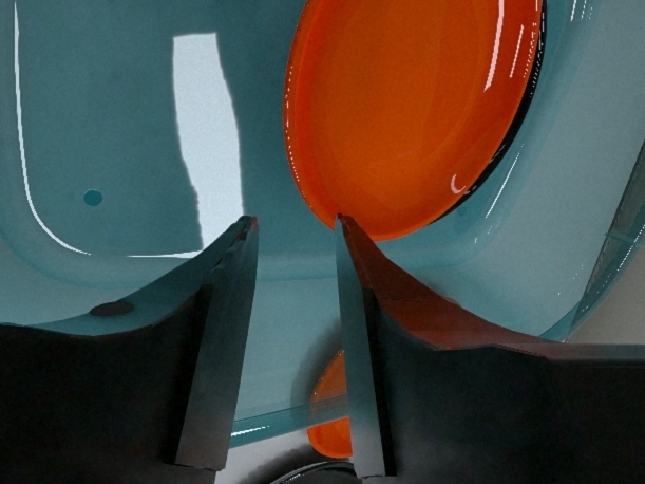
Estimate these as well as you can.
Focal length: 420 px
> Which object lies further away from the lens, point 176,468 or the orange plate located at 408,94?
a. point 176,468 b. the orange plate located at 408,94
b
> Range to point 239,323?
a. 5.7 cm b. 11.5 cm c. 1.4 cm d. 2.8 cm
b
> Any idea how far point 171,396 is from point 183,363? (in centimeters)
0.7 cm
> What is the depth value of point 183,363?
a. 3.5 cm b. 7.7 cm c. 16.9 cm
b
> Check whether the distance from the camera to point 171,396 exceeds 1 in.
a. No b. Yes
b
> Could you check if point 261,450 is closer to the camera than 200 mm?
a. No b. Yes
a
